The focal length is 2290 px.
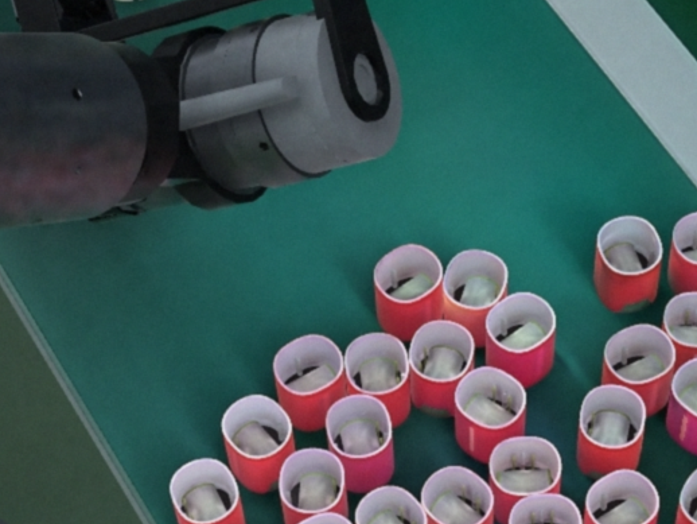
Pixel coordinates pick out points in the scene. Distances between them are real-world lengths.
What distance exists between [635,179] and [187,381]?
231 millimetres

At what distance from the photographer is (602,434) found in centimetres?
98.2

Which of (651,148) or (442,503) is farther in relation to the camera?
(651,148)

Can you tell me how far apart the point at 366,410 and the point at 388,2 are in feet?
0.78

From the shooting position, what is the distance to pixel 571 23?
111.5 cm

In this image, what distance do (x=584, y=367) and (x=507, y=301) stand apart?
0.05m

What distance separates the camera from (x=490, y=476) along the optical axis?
960mm

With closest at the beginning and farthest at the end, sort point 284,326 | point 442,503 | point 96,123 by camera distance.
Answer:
1. point 96,123
2. point 442,503
3. point 284,326

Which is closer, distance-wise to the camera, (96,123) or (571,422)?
(96,123)

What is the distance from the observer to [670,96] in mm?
1090

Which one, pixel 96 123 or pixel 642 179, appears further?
pixel 642 179

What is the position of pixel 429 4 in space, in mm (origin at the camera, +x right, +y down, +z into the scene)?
(40, -126, 1128)

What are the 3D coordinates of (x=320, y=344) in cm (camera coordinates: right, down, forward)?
(-1.2, 3.6, 99.9)

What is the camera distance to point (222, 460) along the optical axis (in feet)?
3.30

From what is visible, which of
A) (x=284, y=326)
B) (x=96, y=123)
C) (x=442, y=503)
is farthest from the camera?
(x=284, y=326)

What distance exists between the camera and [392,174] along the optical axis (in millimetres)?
1078

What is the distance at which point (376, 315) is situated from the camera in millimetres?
1039

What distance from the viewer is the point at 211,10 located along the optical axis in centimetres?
86.5

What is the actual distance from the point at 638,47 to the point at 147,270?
0.26m

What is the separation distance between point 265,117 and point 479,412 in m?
0.21

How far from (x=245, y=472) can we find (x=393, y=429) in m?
0.07

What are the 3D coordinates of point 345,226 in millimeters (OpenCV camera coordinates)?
(-2, -16, 1064)

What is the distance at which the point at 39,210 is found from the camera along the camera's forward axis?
0.77 meters
